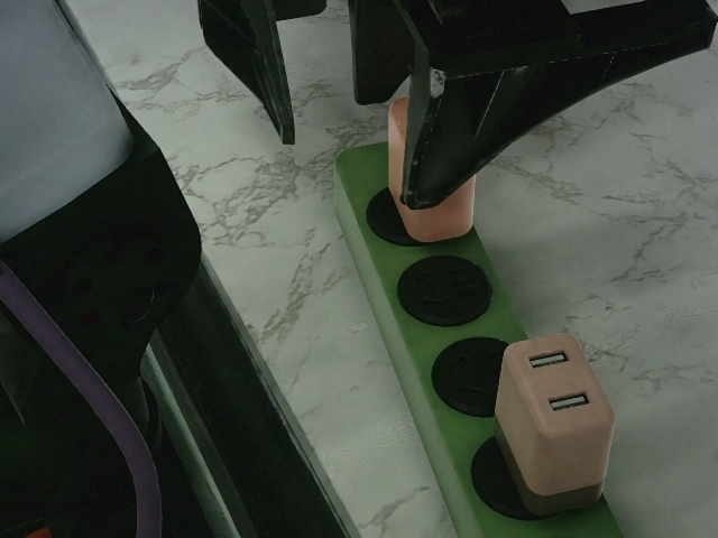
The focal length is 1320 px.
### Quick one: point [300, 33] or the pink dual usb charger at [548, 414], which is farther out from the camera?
point [300, 33]

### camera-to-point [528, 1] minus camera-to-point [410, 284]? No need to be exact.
-3 in

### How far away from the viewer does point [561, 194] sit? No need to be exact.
23 in

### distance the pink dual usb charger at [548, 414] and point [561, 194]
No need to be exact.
8 in

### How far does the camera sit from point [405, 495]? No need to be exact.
19 in

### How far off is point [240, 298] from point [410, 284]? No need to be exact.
3 in

